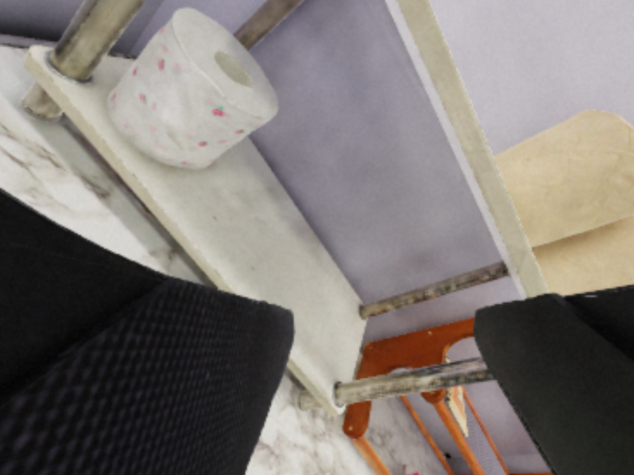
Between point (242, 19) and the beige paper towel roll @ (608, 170), which is nearer the lens?
a: the beige paper towel roll @ (608, 170)
b: point (242, 19)
a
Looking at this photo, what's the depth of point (225, 90)?
a: 9.4 inches
b: 16.6 inches
c: 29.2 inches
d: 5.3 inches
a
What's the camera depth reading for point (626, 443)?
a: 0.6 inches
b: 1.3 inches
c: 0.3 inches
b
does point (422, 363) sit closer to the lens than point (180, 31) does
a: No
b: Yes
a
Looking at this photo, what's the depth of point (310, 178)?
a: 25.7 inches
b: 37.2 inches
c: 17.7 inches
c
Give the depth of point (99, 28) relative to the camera.
a: 9.2 inches
b: 5.3 inches
c: 15.9 inches
a
What distance separates point (310, 178) from the beige paper towel roll @ (608, 170)?
a: 7.3 inches
b: 14.8 inches
b
